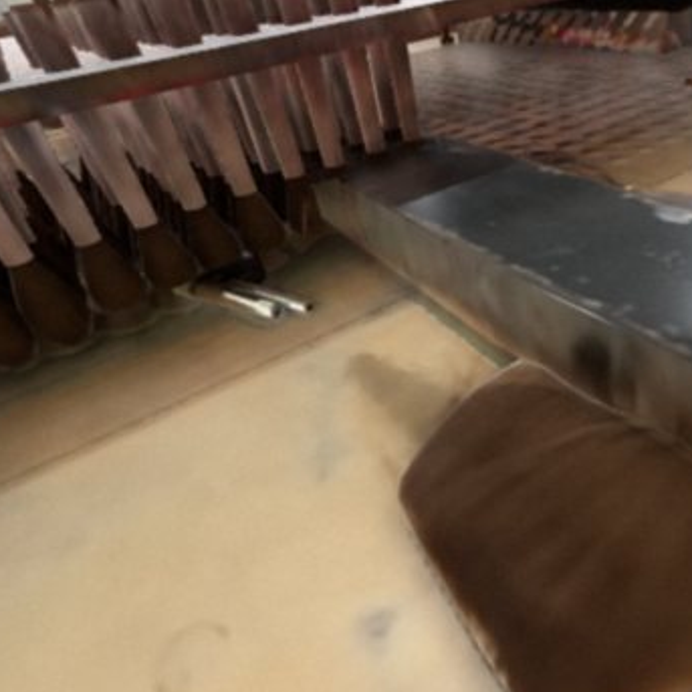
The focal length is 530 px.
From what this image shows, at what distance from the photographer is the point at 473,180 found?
140 millimetres

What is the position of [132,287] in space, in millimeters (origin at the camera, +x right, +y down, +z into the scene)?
(-50, -14, 150)

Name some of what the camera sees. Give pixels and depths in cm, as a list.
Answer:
- reddish-brown perforated plate (241, 124): 17.7 cm

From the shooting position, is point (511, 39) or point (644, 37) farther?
point (511, 39)

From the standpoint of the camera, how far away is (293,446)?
10.4 centimetres

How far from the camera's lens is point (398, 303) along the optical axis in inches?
5.42

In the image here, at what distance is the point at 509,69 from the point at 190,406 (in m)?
0.326

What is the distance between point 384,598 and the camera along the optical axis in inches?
2.89

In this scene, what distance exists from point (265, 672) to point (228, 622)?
1.0cm

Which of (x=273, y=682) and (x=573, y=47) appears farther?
(x=573, y=47)

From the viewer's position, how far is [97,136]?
0.455 ft

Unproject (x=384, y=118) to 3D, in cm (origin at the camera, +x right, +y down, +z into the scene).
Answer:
(1.6, -7.4, 18.1)

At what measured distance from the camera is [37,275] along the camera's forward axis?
0.145m

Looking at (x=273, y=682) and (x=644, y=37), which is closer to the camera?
(x=273, y=682)

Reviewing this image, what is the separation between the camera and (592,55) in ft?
1.108

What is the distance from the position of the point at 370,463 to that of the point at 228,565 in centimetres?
2.8

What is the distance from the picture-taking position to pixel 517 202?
12.3 cm

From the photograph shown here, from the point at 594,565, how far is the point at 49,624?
79 millimetres
